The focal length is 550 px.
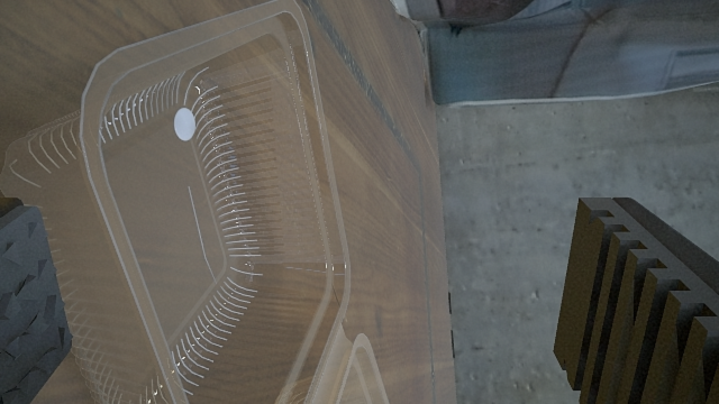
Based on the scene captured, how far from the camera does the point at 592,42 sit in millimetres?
837

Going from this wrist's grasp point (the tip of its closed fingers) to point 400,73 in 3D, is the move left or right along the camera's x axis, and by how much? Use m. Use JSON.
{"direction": "right", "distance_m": 0.058}

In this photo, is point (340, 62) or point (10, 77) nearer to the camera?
point (10, 77)

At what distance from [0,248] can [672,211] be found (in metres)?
0.991

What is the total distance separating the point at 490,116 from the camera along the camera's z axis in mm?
1003

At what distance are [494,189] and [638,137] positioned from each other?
25.2 centimetres

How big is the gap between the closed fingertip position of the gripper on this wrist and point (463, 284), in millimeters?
900

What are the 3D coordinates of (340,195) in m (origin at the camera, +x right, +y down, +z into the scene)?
(-0.013, -0.004, 0.394)

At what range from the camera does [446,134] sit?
1.016m

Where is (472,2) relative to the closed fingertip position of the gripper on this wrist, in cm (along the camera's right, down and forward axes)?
(14.8, -26.2, 61.8)

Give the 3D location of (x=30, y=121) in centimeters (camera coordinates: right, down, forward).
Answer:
(-8.4, -2.1, 14.1)

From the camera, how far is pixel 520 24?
0.827 metres

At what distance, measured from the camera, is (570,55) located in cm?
83.7

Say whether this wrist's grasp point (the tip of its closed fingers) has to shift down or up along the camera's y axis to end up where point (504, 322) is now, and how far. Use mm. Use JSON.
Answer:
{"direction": "down", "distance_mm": 190}

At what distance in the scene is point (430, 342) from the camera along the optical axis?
2.318 feet

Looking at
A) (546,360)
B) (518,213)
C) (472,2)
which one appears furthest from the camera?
(518,213)

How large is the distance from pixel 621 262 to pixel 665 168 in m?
0.974

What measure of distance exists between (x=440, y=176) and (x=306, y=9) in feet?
2.193

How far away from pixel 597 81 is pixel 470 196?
11.07 inches

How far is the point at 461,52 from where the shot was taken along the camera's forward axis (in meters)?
0.886

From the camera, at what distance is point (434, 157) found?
36.92 inches

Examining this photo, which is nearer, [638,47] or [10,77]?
[10,77]

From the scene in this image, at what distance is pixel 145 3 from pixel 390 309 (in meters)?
0.371

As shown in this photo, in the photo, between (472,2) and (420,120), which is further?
(420,120)

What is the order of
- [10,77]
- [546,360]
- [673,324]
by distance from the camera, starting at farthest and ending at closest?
[546,360]
[10,77]
[673,324]

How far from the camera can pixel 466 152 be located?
998 millimetres

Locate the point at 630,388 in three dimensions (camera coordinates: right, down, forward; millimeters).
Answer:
(28, 19, 56)
